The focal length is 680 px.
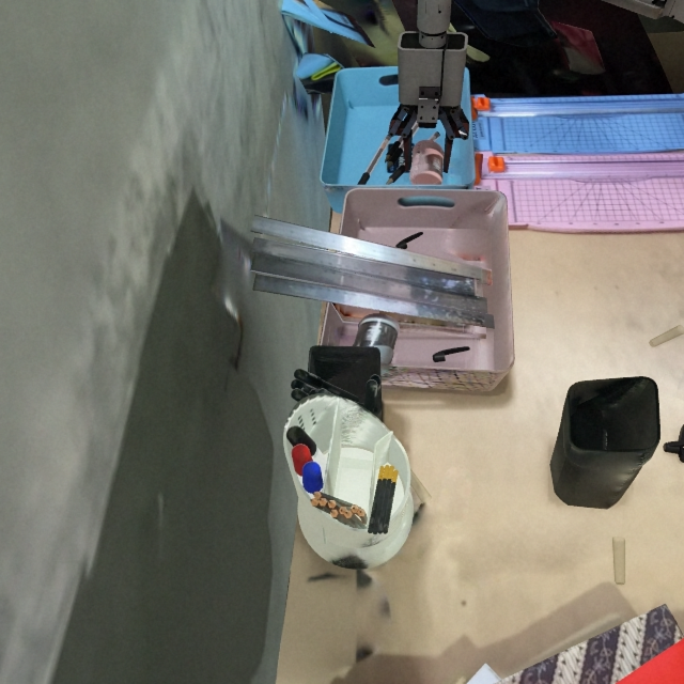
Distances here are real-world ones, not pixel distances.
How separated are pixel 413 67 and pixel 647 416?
51.5 cm

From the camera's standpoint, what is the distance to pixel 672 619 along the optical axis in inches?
23.83

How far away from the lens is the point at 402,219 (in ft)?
3.208

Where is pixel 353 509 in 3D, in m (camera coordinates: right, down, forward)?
(0.009, 0.134, 0.541)

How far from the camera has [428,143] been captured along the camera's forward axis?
3.326 feet

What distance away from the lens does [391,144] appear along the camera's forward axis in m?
1.100

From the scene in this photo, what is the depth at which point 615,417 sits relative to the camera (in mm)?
679

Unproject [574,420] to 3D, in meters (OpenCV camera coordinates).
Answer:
(0.234, 0.079, 0.681)

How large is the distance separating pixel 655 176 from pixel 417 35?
1.364 feet

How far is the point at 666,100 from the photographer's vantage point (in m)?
1.099

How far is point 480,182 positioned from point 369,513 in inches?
22.79

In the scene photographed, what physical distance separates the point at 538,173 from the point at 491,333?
0.989 feet

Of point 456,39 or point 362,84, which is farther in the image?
point 362,84

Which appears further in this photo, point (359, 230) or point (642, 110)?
point (642, 110)

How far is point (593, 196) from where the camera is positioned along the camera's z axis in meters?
0.985

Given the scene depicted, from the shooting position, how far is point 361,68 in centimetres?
112.7

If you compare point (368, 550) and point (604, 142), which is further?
point (604, 142)
